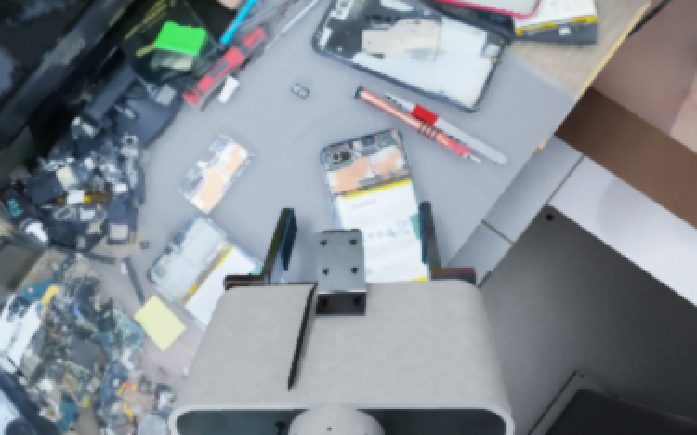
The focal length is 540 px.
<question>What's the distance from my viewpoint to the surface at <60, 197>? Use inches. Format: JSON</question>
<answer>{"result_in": 18.5}</answer>
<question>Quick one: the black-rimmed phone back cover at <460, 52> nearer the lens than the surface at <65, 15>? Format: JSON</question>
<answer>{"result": false}</answer>
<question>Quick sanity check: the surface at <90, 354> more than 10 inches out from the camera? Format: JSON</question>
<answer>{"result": true}</answer>
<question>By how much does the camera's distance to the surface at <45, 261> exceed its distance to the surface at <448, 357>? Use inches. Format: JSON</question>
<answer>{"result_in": 8.5}</answer>
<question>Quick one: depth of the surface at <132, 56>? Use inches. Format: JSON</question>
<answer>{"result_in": 19.0}</answer>
